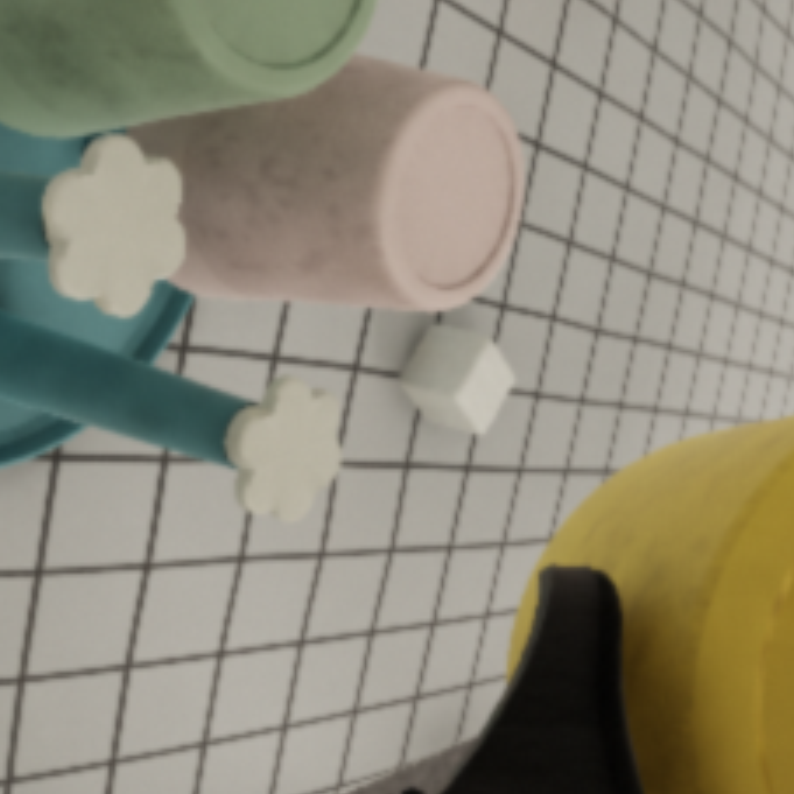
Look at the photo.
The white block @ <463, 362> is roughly 0.04 m across.
